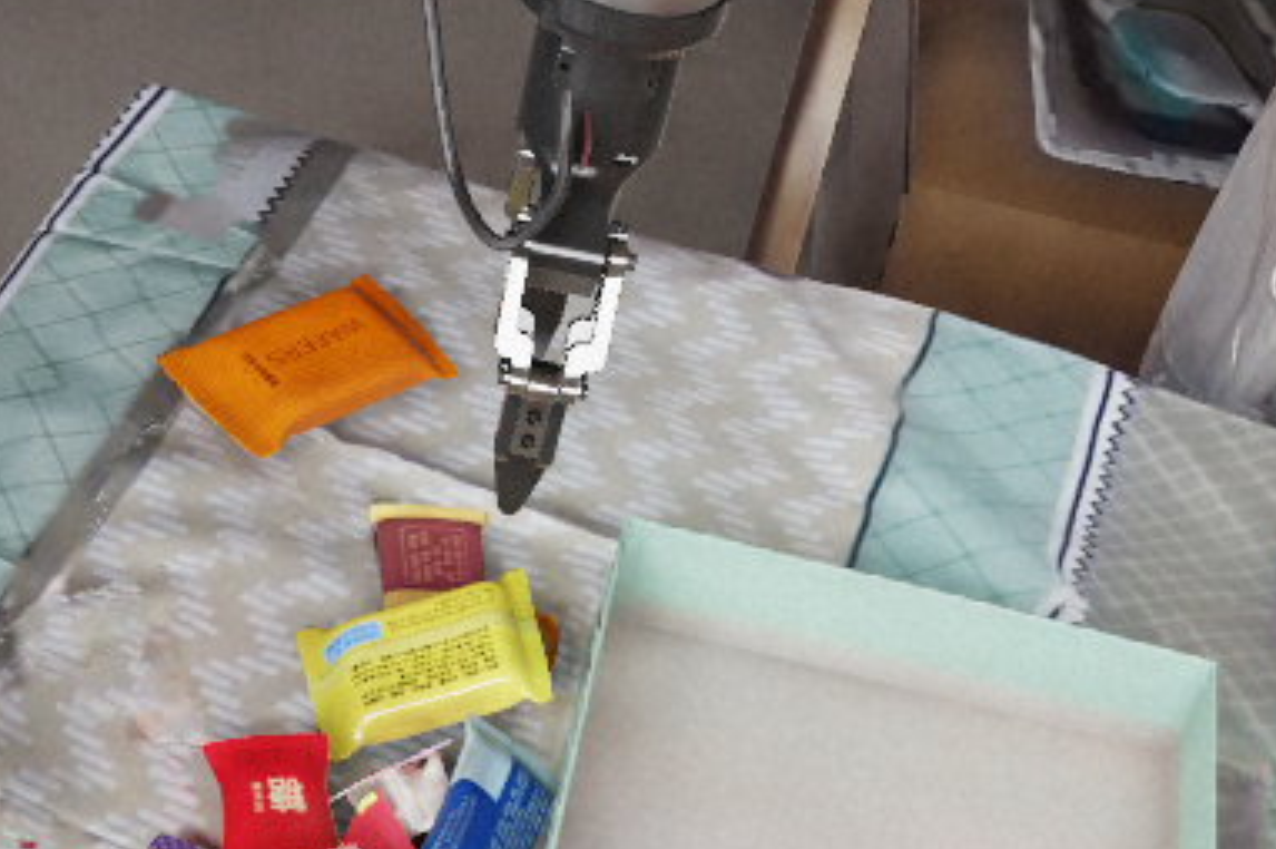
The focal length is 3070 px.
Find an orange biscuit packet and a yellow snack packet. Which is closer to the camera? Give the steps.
Orange biscuit packet: pixel (369, 366), depth ≈ 120.1 cm
Yellow snack packet: pixel (372, 693), depth ≈ 107.2 cm
Compare the depths: 107.2 < 120.1
Answer: yellow snack packet
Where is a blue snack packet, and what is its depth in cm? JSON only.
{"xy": [512, 813], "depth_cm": 104.3}
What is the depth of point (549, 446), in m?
1.02
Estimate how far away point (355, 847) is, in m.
1.00
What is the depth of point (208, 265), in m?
1.26
